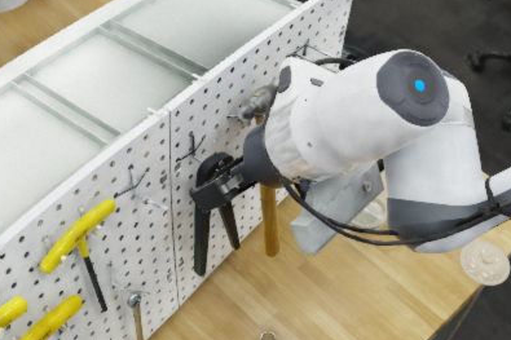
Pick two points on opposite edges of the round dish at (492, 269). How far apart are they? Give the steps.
Actual size ≈ 9.6 cm
Opposite edges: (460, 251), (508, 275)
Apparent size = √((508 − 460)² + (275 − 251)²) = 54 px
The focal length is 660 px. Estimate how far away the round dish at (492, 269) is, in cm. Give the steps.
Distance = focal length × actual size / apparent size = 660 × 9.6 / 54 = 117.3 cm
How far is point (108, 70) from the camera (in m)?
0.779
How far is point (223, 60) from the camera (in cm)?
79.7
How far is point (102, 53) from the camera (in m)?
0.800
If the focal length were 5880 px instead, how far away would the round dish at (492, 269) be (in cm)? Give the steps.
Distance = focal length × actual size / apparent size = 5880 × 9.6 / 54 = 1045.3 cm
